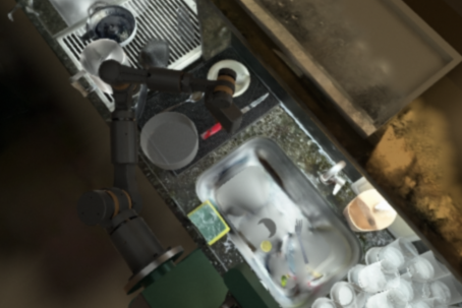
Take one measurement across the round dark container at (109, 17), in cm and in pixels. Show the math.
True span ~ 18.3 cm
Edges: (86, 21), (136, 27)
Apparent span = sqrt((136 - 86)**2 + (27 - 21)**2) = 50 px
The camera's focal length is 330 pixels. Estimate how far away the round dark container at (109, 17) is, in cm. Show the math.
Distance = focal length * true span / apparent span = 330 * 18.3 / 50 = 120.8 cm
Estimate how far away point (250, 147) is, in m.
1.314
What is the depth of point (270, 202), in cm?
133.4
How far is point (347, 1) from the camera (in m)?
0.837
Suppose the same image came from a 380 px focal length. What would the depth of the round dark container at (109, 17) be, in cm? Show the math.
Distance = focal length * true span / apparent span = 380 * 18.3 / 50 = 139.1 cm
